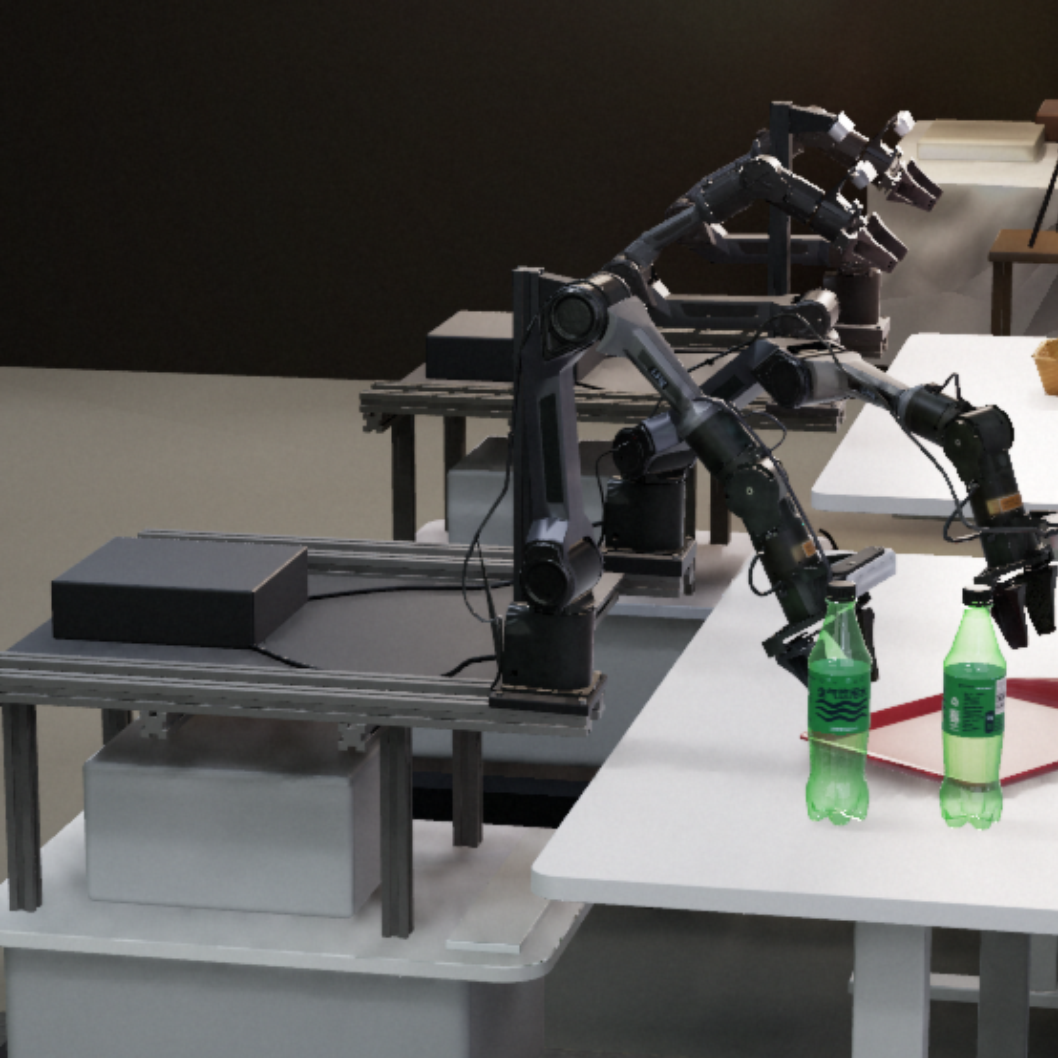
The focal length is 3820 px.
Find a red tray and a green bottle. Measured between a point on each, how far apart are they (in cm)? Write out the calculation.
Red tray: pixel (1037, 720), depth: about 416.5 cm
Green bottle: pixel (984, 657), depth: about 374.7 cm
Difference across the image: about 12.4 cm
Depth difference = 416.5 - 374.7 = 41.8 cm
Total distance = sqrt(difference across the image^2 + depth difference^2) = sqrt(12.4^2 + 41.8^2) = 43.6 cm
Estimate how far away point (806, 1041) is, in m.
5.324
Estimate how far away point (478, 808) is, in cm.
460.1
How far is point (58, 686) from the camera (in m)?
4.106
